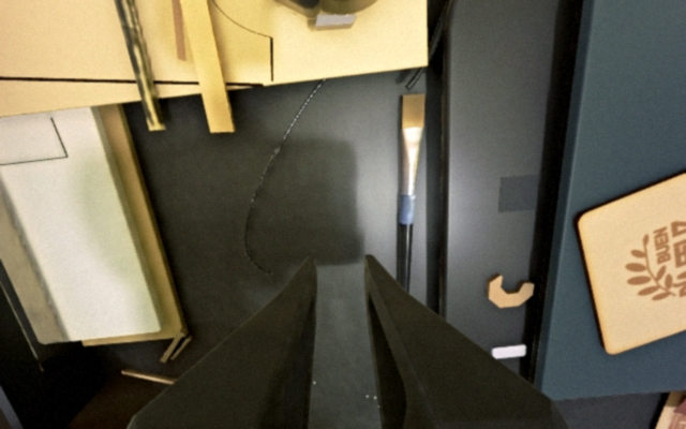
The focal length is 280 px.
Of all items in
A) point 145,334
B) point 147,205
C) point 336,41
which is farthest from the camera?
point 145,334

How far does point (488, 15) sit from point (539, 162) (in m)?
0.070

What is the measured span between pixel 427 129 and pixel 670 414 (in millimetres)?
278

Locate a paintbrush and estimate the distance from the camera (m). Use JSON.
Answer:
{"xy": [417, 111], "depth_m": 0.142}

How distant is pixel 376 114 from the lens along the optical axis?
148mm

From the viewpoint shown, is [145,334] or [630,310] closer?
[630,310]

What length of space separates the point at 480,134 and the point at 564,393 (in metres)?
0.152

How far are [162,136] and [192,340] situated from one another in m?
0.128

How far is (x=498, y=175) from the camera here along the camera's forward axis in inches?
5.46

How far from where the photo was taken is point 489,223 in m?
0.146

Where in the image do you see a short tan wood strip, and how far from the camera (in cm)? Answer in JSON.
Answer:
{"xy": [214, 91], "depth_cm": 12.6}

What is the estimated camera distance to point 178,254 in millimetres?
168

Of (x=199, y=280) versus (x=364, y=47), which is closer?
(x=364, y=47)

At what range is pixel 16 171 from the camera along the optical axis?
0.141 metres

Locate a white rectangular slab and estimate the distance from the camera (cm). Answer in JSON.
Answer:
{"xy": [89, 252], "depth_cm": 15.4}

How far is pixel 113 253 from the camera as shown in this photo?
0.505 feet

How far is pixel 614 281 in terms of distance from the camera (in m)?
0.135

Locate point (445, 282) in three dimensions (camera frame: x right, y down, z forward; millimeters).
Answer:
(56, 37, 155)

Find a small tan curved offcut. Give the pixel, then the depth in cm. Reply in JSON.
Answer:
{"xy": [516, 296], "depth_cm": 15.4}

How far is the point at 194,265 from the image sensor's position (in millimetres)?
170

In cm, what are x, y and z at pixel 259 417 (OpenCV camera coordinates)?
(-1.2, 3.0, 4.2)
